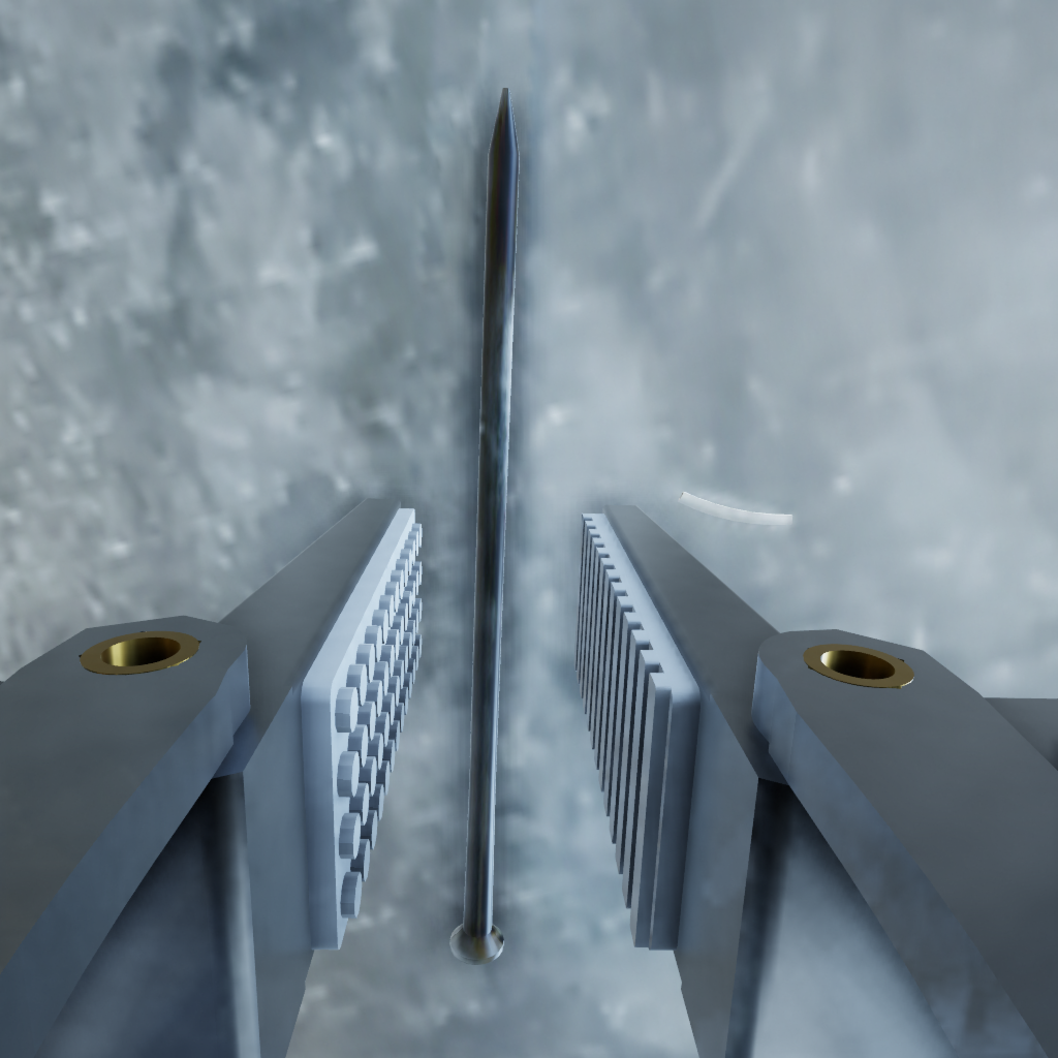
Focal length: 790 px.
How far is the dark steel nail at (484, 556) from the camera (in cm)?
11.9
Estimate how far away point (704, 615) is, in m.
0.066
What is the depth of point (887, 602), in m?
0.126
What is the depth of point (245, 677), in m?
0.045
